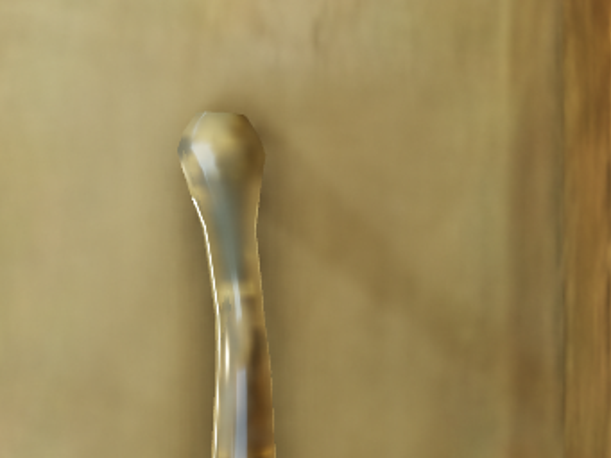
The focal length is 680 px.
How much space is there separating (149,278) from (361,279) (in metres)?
0.04

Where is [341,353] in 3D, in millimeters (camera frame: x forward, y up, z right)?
(116, -21, 6)

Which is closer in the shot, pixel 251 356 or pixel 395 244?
pixel 251 356

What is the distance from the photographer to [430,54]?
0.409ft

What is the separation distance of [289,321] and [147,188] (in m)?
0.03

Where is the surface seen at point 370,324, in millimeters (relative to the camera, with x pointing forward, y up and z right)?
(117, -17, 11)

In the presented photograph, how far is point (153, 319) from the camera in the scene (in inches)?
4.21

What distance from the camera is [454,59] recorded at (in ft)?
0.41

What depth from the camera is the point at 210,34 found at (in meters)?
0.11

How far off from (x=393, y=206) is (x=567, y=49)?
47mm

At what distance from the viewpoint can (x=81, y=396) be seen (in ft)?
0.34

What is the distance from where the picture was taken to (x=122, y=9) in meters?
0.11

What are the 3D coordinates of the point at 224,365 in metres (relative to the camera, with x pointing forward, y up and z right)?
(0.087, -0.018, -0.011)

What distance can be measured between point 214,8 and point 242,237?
40 mm

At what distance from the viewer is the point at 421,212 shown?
122 mm

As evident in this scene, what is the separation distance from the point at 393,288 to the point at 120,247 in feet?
0.15

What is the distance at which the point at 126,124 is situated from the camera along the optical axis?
0.354 ft

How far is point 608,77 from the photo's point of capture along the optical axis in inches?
5.65

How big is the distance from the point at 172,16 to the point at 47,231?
4.0cm
